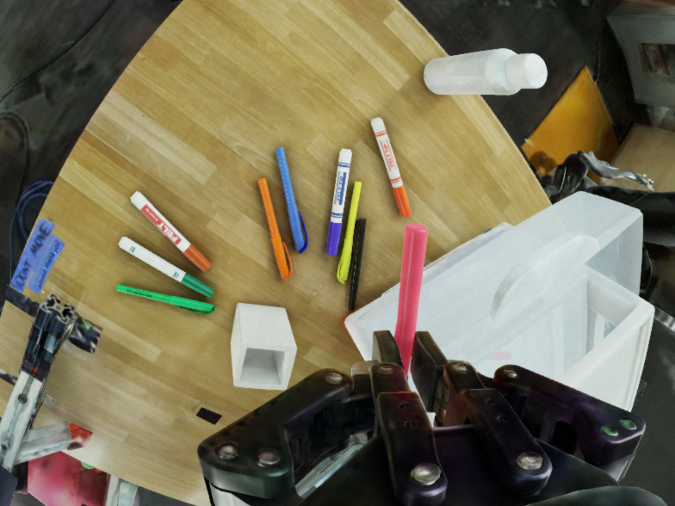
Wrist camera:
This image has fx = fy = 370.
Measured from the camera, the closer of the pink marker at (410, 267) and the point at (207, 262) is the pink marker at (410, 267).
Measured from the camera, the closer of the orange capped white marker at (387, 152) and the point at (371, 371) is the point at (371, 371).
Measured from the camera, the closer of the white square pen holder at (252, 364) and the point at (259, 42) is the point at (259, 42).
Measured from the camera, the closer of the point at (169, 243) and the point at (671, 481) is the point at (169, 243).
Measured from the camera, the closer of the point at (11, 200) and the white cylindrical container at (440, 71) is the white cylindrical container at (440, 71).
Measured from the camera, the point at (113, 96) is 34.4 centimetres away.
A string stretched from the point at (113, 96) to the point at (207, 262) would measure 23.5 centimetres.
